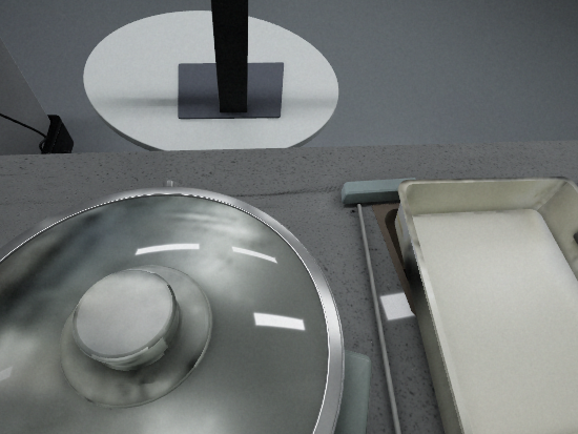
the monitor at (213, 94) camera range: 764mm
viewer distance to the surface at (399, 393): 319mm
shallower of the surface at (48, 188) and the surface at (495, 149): the surface at (48, 188)
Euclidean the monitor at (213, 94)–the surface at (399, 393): 695mm
